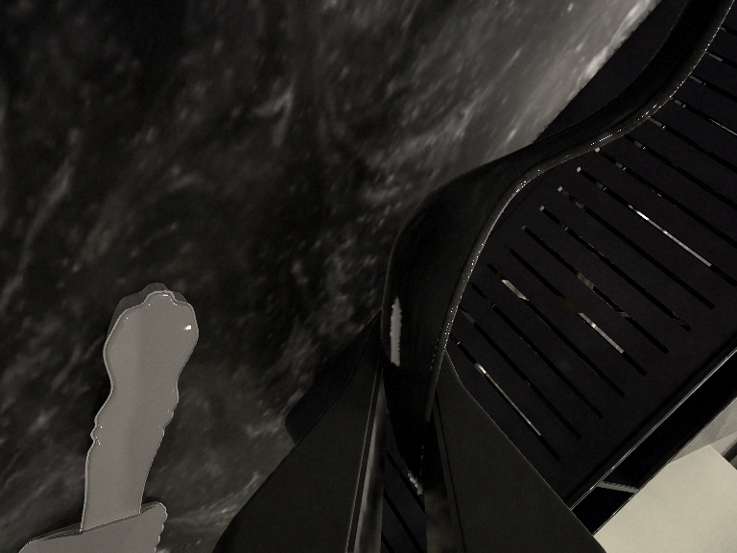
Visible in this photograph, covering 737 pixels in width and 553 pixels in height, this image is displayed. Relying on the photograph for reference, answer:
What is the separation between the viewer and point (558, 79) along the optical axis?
0.24m

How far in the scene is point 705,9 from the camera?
11.0 centimetres

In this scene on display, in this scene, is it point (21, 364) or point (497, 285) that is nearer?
point (21, 364)

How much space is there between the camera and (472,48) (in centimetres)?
20.7

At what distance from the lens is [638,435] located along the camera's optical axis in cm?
19.8

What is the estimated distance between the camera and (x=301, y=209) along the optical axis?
212 millimetres

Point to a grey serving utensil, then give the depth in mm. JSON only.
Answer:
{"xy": [141, 392], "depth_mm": 209}

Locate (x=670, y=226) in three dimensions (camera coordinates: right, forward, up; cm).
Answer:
(10.3, 21.4, 1.7)

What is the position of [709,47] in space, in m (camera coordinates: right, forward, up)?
(0.123, 0.225, 0.082)

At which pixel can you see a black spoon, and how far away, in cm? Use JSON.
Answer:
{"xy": [463, 231], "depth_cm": 11.4}

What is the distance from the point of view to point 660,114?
22.9 centimetres

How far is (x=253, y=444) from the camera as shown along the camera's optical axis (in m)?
0.29

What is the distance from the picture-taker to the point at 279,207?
0.21m

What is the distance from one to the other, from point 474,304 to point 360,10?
11.9 cm

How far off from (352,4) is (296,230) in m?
0.07

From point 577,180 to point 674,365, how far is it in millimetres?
78

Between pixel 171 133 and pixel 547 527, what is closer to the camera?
pixel 547 527

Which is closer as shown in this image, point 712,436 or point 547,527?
point 547,527

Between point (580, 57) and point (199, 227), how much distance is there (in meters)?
0.15
